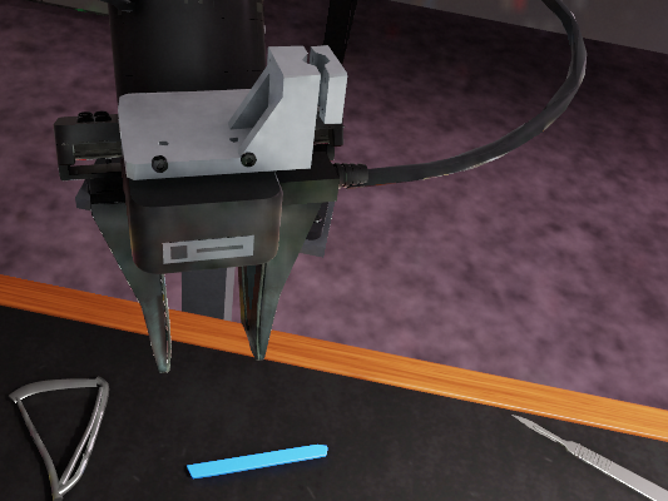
Input: Checking: how far is the surface at x=499, y=467 from my camera right now? Answer in a sentence.
Output: The image puts the surface at x=499, y=467 at a depth of 0.530 m.
Input: Checking: how far is the surface at x=212, y=459 from my camera right now? Answer in a sentence.
Output: The image puts the surface at x=212, y=459 at a depth of 0.504 m.
Input: Checking: how far is the light blue stick located at x=198, y=471 from my camera right now? Answer in a sentence.
Output: The image puts the light blue stick located at x=198, y=471 at a depth of 0.493 m.
Input: Checking: how far is the surface at x=255, y=412 from my camera right now? Answer in a sentence.
Output: The image puts the surface at x=255, y=412 at a depth of 0.532 m.
